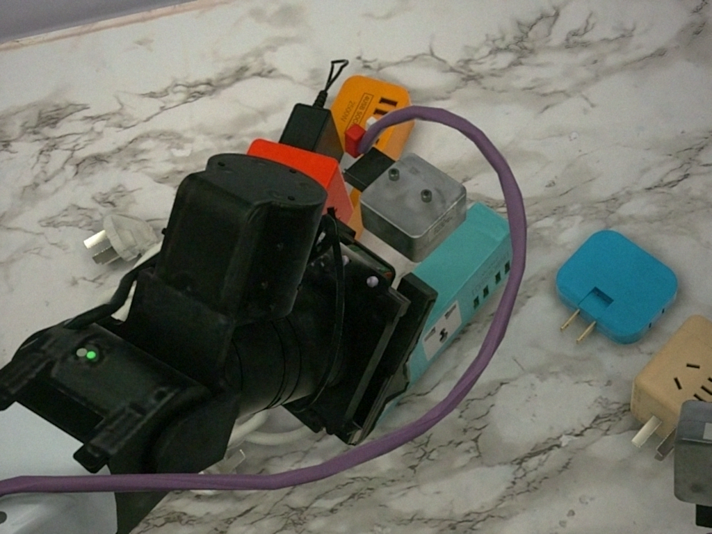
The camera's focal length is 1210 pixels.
Prompt: Please report how much more distance separates the camera from the spot at pixel x=3, y=217 than from the blue plug adapter seen at x=630, y=268.
Response: roughly 11.6 cm

Prompt: camera to the spot at pixel x=479, y=181 distance pls
Response: roughly 82.0 cm

Prompt: Not the pixel distance, the real one: how far is the blue plug adapter seen at x=630, y=268 from the spot at pixel x=530, y=330?
Response: roughly 7.3 cm

Prompt: I need to know: is the spot at pixel x=228, y=78 over 180 cm from the camera? (yes/no)
Response: no

Prompt: In this picture, how far from the camera is the spot at pixel x=460, y=236?
Response: roughly 74.5 cm

